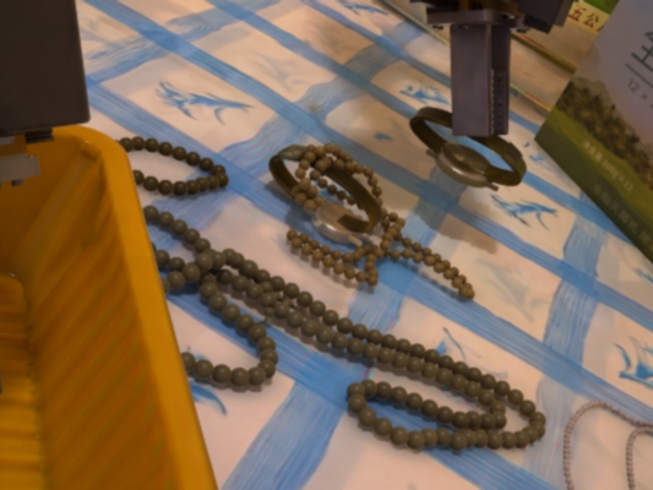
- What's the straight distance from the brown bead necklace at (x=469, y=293) over to the thin bead necklace at (x=629, y=457)?
- 12.8 cm
- Could you check which is nearer to the camera, the dark green bead necklace at (x=268, y=358) or the dark brown watch at (x=346, y=227)?
- the dark green bead necklace
- Distance between the point at (x=43, y=94) and the dark brown watch at (x=346, y=227) please
- 27.0 cm
